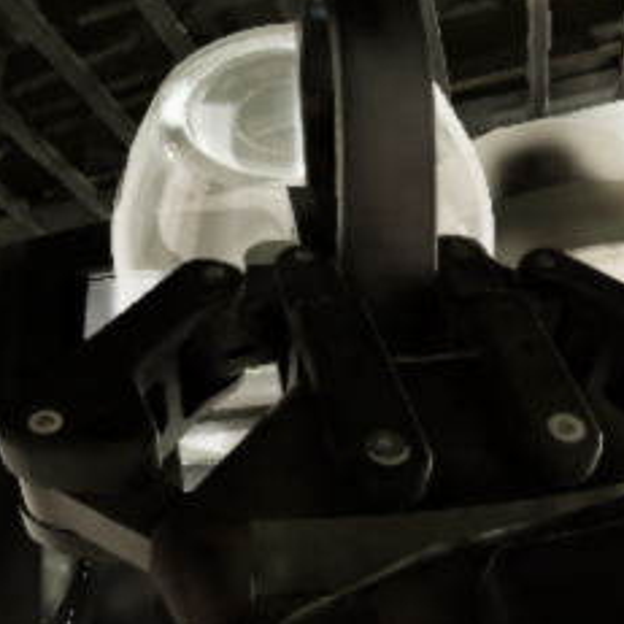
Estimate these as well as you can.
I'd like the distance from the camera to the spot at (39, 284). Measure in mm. 404 millimeters
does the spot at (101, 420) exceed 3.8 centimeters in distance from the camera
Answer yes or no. yes
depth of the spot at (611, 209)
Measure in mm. 320 millimeters
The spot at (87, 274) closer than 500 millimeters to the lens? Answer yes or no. yes
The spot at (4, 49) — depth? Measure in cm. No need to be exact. 30 centimeters
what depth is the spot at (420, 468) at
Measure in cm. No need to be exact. 8 centimeters
